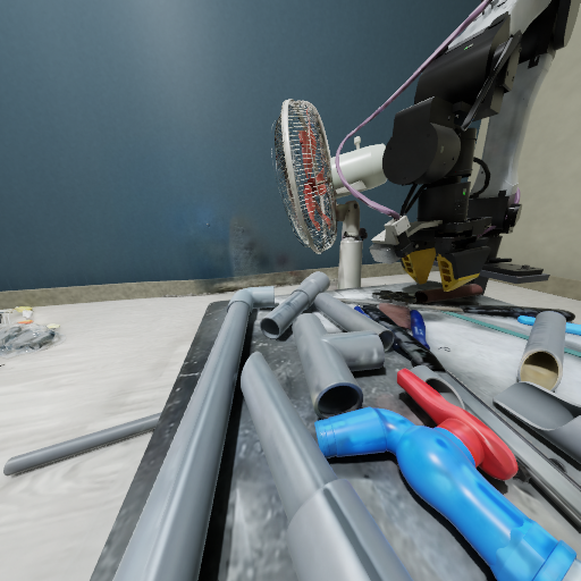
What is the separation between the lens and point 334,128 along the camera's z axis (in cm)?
113.7

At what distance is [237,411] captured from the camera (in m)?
0.145

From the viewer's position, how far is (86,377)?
0.575m

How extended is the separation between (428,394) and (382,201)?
147.8 centimetres

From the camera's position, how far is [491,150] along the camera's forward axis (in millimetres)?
373

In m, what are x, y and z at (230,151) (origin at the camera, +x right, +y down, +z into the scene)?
(-0.303, -0.706, 1.028)

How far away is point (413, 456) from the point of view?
0.092 m

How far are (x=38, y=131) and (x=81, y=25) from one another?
0.461m

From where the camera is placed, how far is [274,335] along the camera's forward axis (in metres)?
0.236

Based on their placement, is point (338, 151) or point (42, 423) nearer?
point (338, 151)

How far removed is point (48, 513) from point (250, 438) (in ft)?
1.478

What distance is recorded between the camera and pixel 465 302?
1.049 ft

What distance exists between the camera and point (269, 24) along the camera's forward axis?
0.930 metres

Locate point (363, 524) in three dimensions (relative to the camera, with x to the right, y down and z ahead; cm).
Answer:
(2.4, 7.6, 6.6)

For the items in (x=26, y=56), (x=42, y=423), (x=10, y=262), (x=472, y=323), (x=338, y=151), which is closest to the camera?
(x=472, y=323)

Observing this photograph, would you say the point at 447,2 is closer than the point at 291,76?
No

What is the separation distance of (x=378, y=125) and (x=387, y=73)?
0.791 feet
